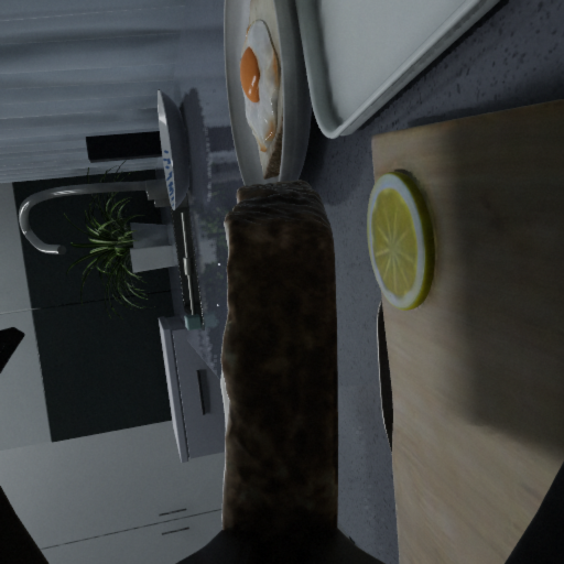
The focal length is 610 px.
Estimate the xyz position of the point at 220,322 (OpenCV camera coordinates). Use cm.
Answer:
(-10.6, 7.0, 105.6)

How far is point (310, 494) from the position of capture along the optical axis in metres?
0.091

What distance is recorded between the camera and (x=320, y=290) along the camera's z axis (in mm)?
96

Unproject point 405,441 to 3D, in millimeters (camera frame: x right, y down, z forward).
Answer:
(58, 74, 283)

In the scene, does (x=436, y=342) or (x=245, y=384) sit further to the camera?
(x=436, y=342)

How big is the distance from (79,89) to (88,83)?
74 mm

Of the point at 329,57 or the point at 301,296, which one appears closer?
the point at 301,296

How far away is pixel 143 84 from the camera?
137.4 cm

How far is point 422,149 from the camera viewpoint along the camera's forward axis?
0.752 ft

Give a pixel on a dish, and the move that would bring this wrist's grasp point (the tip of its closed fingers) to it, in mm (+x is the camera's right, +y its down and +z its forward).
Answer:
(181, 176), offset (-198, -254, 1077)

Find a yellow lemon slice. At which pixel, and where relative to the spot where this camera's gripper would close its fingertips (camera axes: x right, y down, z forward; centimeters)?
(390, 215), offset (4.6, -7.5, 13.3)

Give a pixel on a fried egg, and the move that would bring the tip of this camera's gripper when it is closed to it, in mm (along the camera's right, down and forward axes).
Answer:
(260,46), offset (-14, -207, 292)

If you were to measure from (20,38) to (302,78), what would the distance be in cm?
83.1

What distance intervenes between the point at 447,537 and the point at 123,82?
1245 mm

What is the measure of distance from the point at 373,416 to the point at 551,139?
0.245 metres

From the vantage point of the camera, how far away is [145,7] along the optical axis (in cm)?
95.5

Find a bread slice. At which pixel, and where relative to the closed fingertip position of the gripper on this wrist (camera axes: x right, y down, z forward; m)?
(278, 483), offset (0.000, -0.017, -0.031)

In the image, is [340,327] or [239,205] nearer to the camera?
[239,205]

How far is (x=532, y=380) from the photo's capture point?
0.598ft

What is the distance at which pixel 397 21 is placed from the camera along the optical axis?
0.265m

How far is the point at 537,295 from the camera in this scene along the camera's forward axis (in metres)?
0.175
